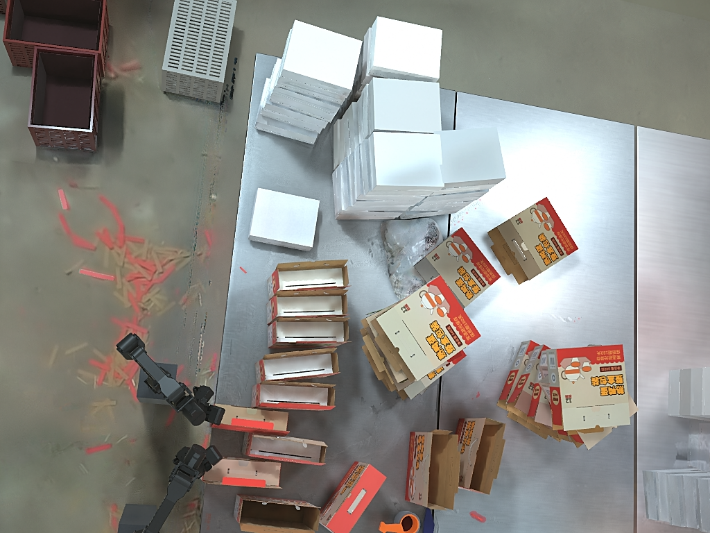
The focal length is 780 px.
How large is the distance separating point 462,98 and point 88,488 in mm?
2519

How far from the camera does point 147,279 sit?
3.88 m

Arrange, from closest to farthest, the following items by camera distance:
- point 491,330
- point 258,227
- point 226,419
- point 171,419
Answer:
point 226,419, point 258,227, point 491,330, point 171,419

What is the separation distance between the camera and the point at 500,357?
11.225 feet

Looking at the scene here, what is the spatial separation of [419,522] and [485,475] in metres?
0.33

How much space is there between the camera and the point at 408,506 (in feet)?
10.48

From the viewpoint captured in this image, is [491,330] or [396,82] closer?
[396,82]

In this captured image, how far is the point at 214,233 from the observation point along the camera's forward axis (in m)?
4.01

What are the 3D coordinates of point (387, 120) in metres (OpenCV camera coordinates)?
(0.123, -0.544, 2.902)

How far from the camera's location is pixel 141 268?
387.9 cm

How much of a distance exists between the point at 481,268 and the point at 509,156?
599 millimetres

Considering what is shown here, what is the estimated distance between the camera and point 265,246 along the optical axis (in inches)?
128.22

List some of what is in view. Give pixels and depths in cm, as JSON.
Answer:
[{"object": "white container", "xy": [390, 51], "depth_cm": 296.1}, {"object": "orange tape dispenser", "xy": [410, 520], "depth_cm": 318.5}, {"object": "open cardboard box", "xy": [308, 517], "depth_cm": 299.5}]

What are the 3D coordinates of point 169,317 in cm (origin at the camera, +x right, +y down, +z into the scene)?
(-92.2, 25.3, 386.8)

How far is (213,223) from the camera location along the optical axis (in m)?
4.02

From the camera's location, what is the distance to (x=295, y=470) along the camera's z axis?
3.11 meters

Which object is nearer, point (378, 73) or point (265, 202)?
point (378, 73)

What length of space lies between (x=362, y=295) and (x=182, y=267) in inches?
43.39
